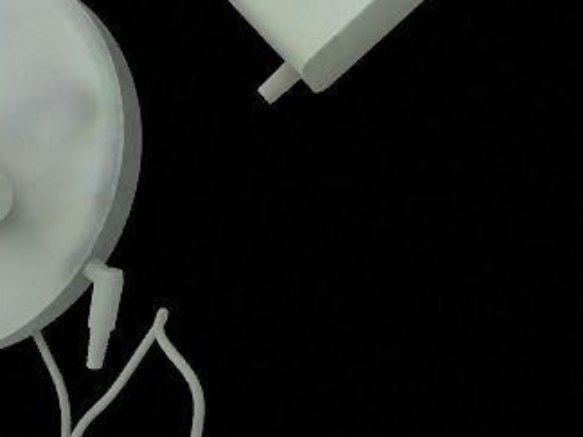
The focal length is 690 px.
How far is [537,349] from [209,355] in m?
0.104

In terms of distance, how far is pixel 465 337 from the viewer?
0.217m

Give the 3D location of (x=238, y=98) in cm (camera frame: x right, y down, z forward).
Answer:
(-1.9, -4.3, 24.3)

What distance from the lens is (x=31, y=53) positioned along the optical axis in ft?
0.804

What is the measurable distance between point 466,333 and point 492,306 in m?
0.011

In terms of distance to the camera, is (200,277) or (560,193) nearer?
(560,193)

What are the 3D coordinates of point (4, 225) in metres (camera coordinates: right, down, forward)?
(-0.100, 0.003, 0.239)

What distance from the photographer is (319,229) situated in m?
0.231

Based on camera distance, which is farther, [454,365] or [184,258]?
[184,258]

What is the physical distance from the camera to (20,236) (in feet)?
0.778

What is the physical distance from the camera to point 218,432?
0.755 feet

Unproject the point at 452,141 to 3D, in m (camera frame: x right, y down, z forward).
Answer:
(0.052, -0.025, 0.225)

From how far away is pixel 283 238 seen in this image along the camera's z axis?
0.765 ft

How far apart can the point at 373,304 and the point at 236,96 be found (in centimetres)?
8.6

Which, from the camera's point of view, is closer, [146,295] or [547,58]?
[547,58]

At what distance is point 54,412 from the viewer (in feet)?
0.800

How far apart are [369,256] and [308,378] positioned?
0.145 ft

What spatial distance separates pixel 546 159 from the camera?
21.8 centimetres

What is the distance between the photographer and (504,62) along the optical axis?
0.734 feet

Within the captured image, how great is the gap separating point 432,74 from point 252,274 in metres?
0.089

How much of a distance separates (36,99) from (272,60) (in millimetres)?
85
